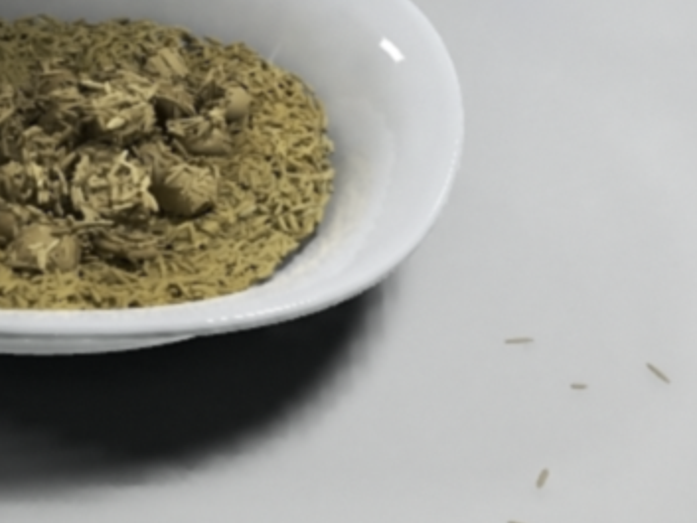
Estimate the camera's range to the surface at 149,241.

roughly 29.7 centimeters

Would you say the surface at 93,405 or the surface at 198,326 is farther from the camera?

the surface at 93,405

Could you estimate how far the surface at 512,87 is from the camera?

roughly 41.7 centimeters

